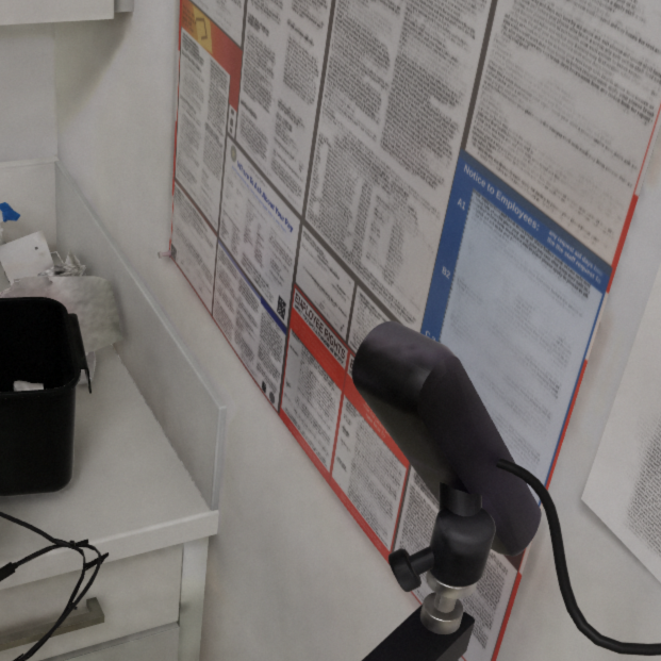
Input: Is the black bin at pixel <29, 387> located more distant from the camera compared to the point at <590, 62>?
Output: yes
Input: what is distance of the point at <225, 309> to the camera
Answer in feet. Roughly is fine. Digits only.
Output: 4
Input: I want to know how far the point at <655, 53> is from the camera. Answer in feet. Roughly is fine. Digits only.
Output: 2
